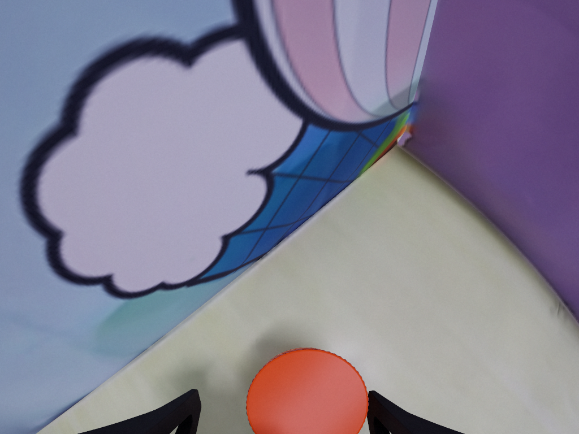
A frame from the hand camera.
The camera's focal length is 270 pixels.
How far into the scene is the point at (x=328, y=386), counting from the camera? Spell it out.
Ninety-three millimetres.

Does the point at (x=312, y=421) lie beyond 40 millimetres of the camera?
Yes.

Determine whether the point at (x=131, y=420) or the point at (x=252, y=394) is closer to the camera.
The point at (x=131, y=420).

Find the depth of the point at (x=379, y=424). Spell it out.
Ninety-seven millimetres.

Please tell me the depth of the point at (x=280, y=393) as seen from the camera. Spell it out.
Ninety-two millimetres.

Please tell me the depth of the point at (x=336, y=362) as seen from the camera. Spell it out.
Ninety-eight millimetres.

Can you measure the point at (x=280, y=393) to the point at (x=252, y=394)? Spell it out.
Twelve millimetres.

